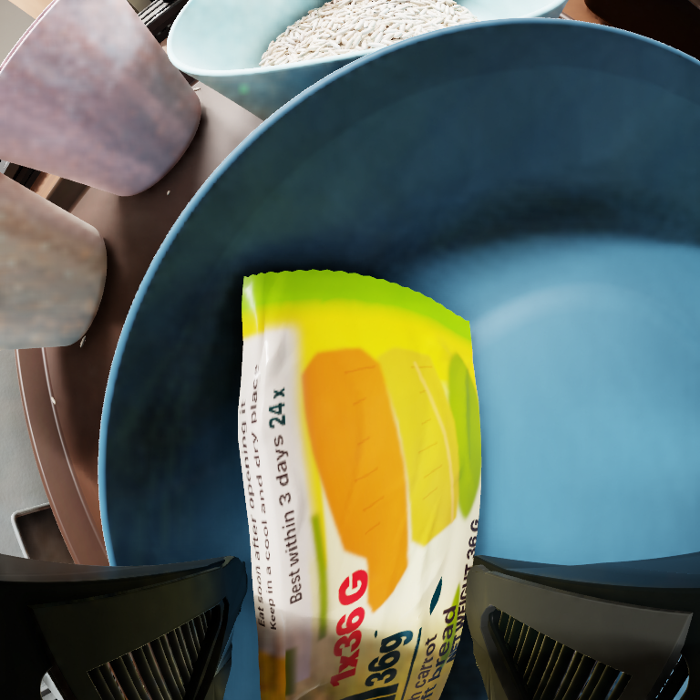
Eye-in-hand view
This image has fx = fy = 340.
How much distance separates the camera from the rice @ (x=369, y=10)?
Around 8.1 centimetres
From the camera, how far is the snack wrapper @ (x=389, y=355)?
Around 6.6 centimetres
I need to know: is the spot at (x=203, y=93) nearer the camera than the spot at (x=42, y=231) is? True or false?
False
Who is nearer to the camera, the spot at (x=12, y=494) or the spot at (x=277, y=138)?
The spot at (x=277, y=138)
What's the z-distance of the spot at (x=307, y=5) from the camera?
Around 9.2 centimetres
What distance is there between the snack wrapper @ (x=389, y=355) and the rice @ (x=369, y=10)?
Around 12.6 centimetres
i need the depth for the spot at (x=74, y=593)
Around 2.0 centimetres
